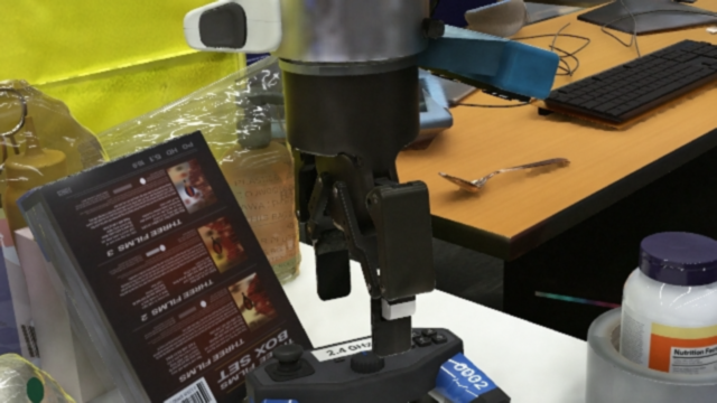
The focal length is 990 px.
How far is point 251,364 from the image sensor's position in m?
0.64

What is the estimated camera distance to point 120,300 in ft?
1.93

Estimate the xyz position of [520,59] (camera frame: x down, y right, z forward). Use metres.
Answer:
(-0.074, 0.085, 0.516)

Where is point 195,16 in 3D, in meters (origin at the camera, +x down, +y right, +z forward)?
(-0.100, -0.088, 0.534)

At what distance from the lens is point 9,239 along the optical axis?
638 mm

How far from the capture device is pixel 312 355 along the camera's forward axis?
0.62m

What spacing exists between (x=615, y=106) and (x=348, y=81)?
0.91m

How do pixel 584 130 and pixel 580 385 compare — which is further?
pixel 584 130

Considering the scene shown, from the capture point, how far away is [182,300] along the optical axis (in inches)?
24.42

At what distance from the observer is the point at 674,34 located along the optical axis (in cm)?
188.5

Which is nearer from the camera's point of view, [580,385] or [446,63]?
[446,63]

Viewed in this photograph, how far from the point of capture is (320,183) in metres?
0.57

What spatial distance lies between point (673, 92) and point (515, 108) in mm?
227

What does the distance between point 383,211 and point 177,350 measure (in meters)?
0.19

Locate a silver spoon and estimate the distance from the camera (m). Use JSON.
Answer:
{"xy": [481, 184], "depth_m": 1.108}

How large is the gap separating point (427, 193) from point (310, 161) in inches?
4.74

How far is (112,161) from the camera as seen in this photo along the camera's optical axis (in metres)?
0.62

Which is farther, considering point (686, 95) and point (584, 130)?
point (686, 95)

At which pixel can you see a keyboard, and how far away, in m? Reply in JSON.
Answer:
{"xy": [614, 95], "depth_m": 1.384}
